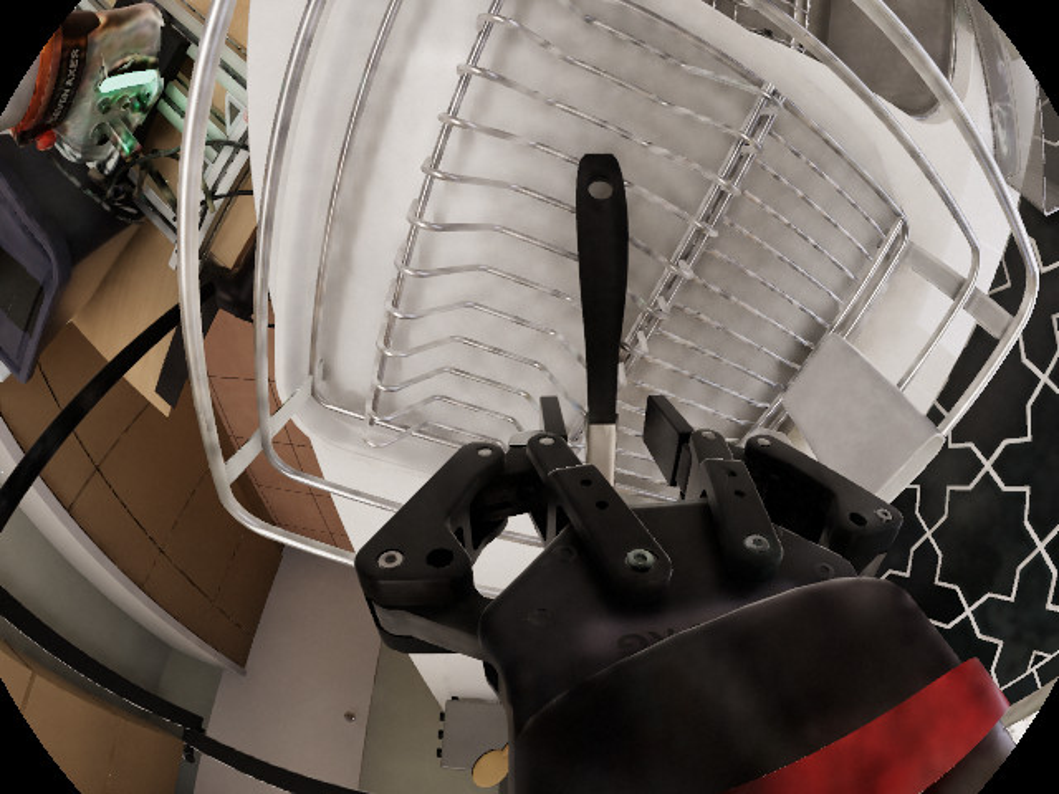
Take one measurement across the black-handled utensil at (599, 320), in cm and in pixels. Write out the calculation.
Real size ≈ 1.9 cm
Edges: (582, 320), (623, 320)
Apparent size = 623 − 582 = 41 px
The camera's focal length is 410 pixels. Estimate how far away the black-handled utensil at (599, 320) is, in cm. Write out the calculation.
Depth = focal length × real size / apparent size = 410 × 1.9 / 41 = 19.0 cm
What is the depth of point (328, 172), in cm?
19.5
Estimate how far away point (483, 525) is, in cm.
11.9
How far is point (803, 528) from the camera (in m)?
0.104
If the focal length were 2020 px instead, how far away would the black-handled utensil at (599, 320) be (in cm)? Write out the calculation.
Depth = focal length × real size / apparent size = 2020 × 1.9 / 41 = 93.6 cm
